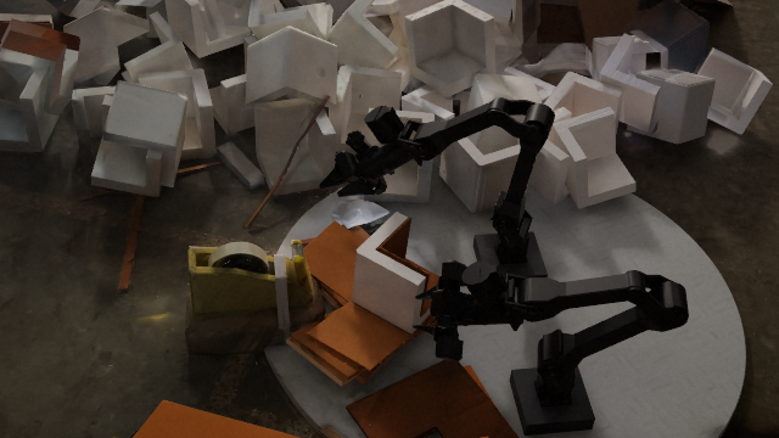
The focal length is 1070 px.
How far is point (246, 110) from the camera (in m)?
2.63
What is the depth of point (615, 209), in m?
2.62
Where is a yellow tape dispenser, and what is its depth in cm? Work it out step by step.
Location: (256, 309)
Endpoints: (187, 300), (321, 294)
Size in the image = sqrt((321 - 187)^2 + (300 - 294)^2) = 134 px
True size: about 26.8 cm
Depth = focal length * true size / size in the image = 1070 * 26.8 / 134 = 214.0 cm
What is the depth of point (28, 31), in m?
2.44
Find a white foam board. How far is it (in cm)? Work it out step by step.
Location: (393, 288)
Endpoints: (372, 234), (400, 328)
Size in the image = sqrt((400 - 372)^2 + (328 - 234)^2) = 98 px
True size: about 20.4 cm
Depth = focal length * true size / size in the image = 1070 * 20.4 / 98 = 222.7 cm
